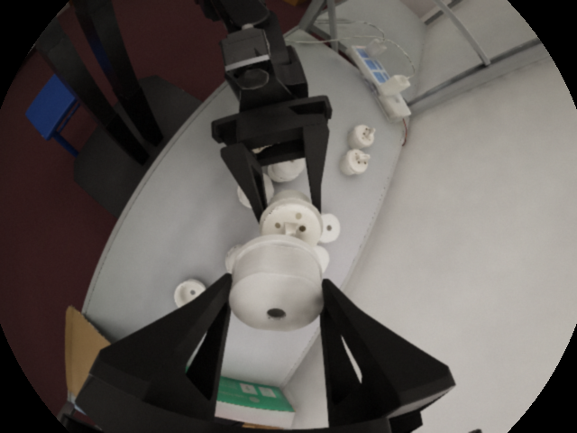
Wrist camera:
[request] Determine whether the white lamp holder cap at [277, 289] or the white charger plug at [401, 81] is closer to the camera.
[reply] white lamp holder cap
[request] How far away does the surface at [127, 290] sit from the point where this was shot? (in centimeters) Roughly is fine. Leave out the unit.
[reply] 26
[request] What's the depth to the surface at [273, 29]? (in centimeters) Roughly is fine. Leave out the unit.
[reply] 16
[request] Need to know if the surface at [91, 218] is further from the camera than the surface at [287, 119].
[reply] Yes.
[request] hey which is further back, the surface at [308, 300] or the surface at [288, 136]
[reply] surface at [288, 136]
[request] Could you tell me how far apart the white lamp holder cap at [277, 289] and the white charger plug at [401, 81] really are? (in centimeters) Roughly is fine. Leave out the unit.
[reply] 53
